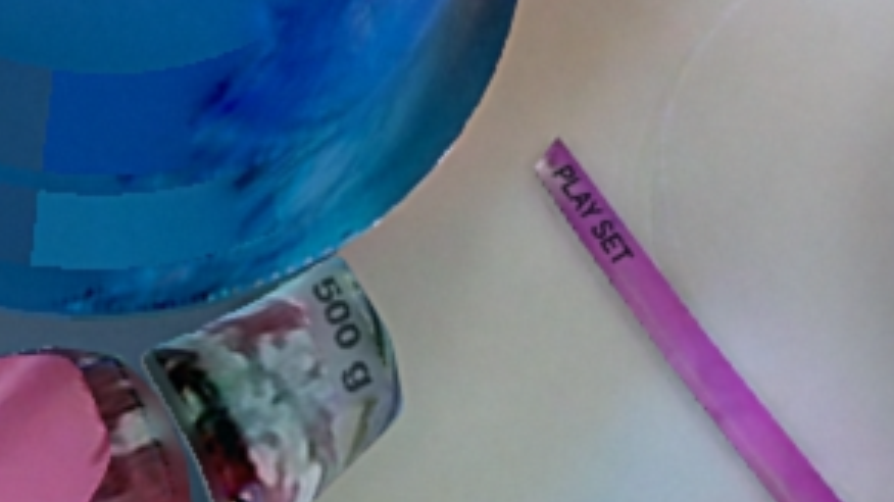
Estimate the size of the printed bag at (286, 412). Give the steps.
Real size ≈ 12.2 cm
Opposite edges: (193, 461), (394, 357)
Apparent size = √((394 − 193)² + (461 − 357)²) = 226 px
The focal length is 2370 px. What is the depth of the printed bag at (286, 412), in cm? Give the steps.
Depth = focal length × real size ÷ apparent size = 2370 × 12.2 ÷ 226 = 127.9 cm
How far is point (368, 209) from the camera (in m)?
1.286
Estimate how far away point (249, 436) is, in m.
1.236
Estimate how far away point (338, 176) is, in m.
1.264
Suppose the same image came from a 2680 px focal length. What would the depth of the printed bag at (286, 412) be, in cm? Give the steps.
Depth = focal length × real size ÷ apparent size = 2680 × 12.2 ÷ 226 = 144.7 cm
